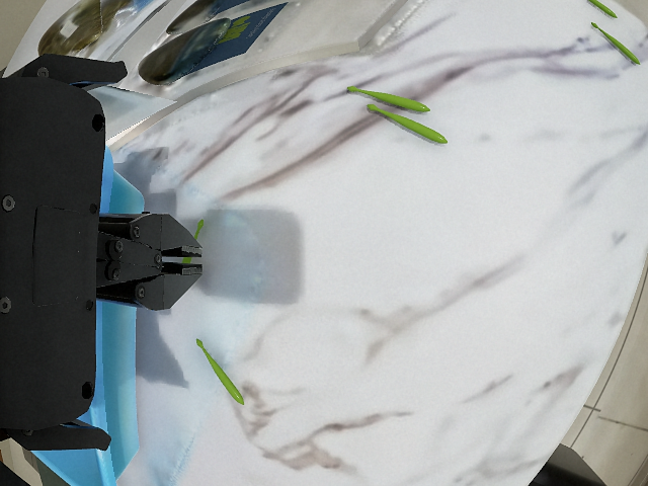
1. How much higher or lower than the tool line is the green soft lure near (214, 365), as seen by the wrist camera?
58 millimetres down
2. What's the approach distance from the fingertips to the spot at pixel (130, 413)?
6 millimetres
3. Give the distance from the end effector fingertips to the spot at pixel (130, 325).
61 millimetres
4. How far is the spot at pixel (130, 413) displaced vertically from the end effector's aim, in the end effector frame?
104 millimetres down
5. Give the along-axis distance from the fingertip plane to the green soft lure near (214, 365).
7 millimetres
